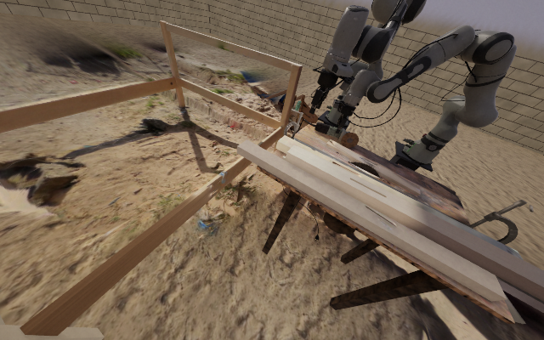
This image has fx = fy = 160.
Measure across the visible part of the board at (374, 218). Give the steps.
True size ≈ 8.2 cm
Edges: (368, 229), (378, 211)
Size in pixels = √((378 − 368)² + (229 − 211)²) = 21 px
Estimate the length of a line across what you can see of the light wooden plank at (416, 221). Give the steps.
True size ≈ 9.4 cm
Edges: (412, 230), (423, 209)
Size in pixels = √((423 − 412)² + (230 − 209)²) = 24 px
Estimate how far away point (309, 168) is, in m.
0.680
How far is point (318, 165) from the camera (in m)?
0.671
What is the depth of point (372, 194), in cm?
61.4
